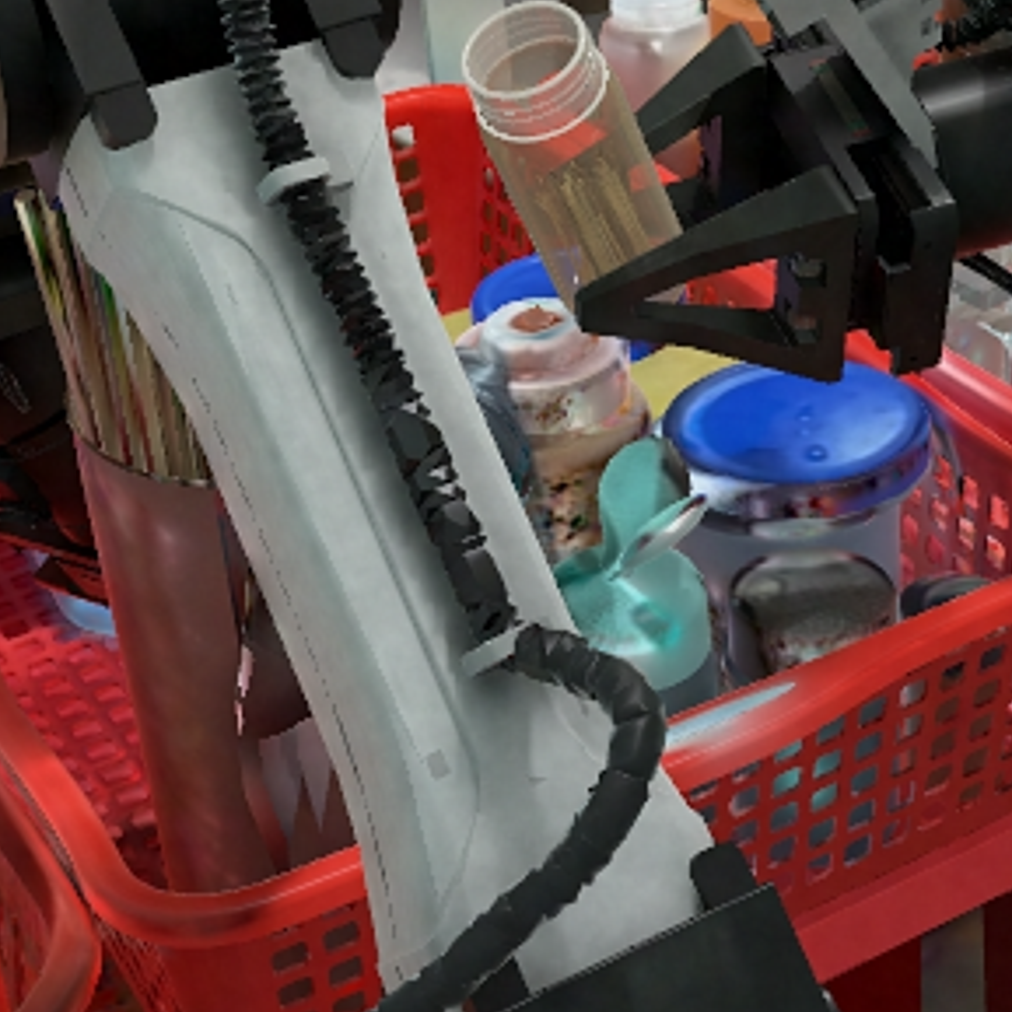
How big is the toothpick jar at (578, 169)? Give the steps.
Actual size ≈ 7.8 cm
Opposite edges: (500, 10), (625, 262)
Apparent size = √((625 − 500)² + (262 − 10)²) = 281 px
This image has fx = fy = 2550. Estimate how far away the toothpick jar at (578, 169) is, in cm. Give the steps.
Depth = focal length × actual size / apparent size = 2550 × 7.8 / 281 = 70.8 cm
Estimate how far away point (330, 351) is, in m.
0.508
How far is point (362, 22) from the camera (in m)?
0.532
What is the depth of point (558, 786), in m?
0.491
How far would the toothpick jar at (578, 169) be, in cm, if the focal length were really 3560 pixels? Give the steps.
Depth = focal length × actual size / apparent size = 3560 × 7.8 / 281 = 98.8 cm
